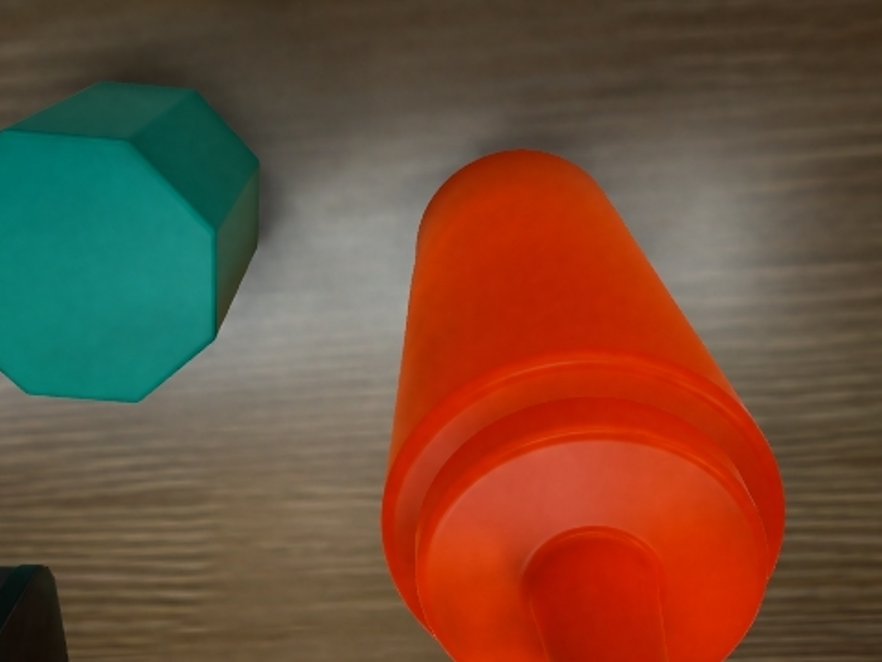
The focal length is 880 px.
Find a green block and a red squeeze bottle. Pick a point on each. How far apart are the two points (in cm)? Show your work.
Green block: pixel (78, 251), depth ≈ 11.5 cm
Red squeeze bottle: pixel (640, 466), depth ≈ 6.6 cm
Gap in the image plane ≈ 6.3 cm
Depth gap = 11.5 − 6.6 = 4.9 cm
Distance = √(gap in the image plane² + depth gap²) = √(6.3² + 4.9²) = 8.0 cm
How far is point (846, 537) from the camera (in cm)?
18.3
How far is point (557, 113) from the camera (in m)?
0.148
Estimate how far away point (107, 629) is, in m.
0.194
